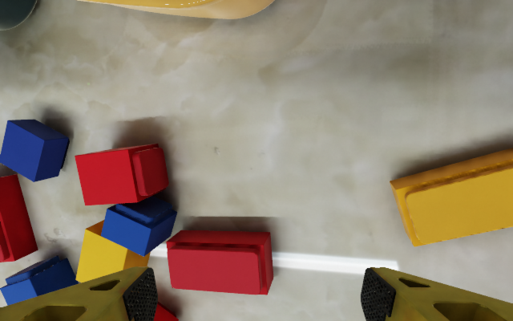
<question>What's the biggest dimension of the red toy brick at (203, 255), in meters? No need to be exact. Answer in a sentence.</question>
<answer>Measured along its longest side, the red toy brick at (203, 255) is about 0.06 metres.</answer>
<question>How far apart are the small blue toy brick at (30, 160) and the long yellow toy brick at (477, 205) in real space, point to point, in meters? No need to be exact. Answer in a sentence.</question>
<answer>distance from the small blue toy brick at (30, 160) to the long yellow toy brick at (477, 205) is roughly 0.26 metres</answer>
<question>Tell me if the red toy brick at (203, 255) would slide into a 0.08 metres opening without touching the sides. Yes or no?</question>
<answer>Yes</answer>
<question>Quick one: depth of the red toy brick at (203, 255), in meters? No need to be exact. Answer in a sentence.</question>
<answer>The distance between the lens and the red toy brick at (203, 255) is 0.18 metres.</answer>
